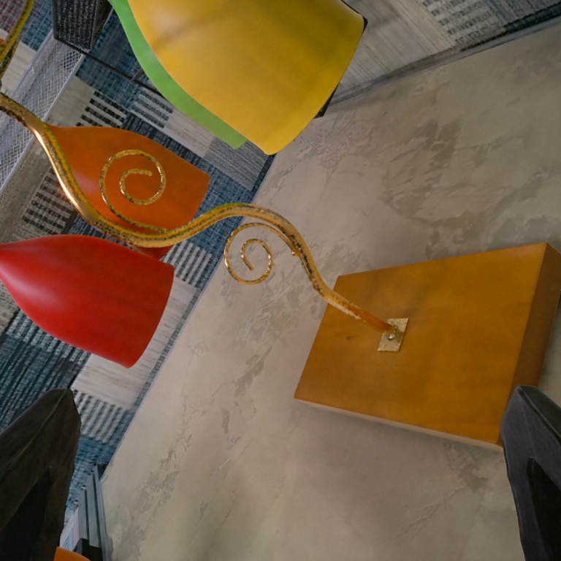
Operator: the camera and the black mesh shelf organizer at (101, 6) less than 30 centimeters apart? True or false?
Robot: False
Operator: What's the z-distance of the white wire basket at (29, 69) from the camera?
Robot: I'd estimate 73.8 centimeters.
Operator: please estimate depth for the wine glass rack at (364, 364)
Robot: I'd say 39.3 centimeters.
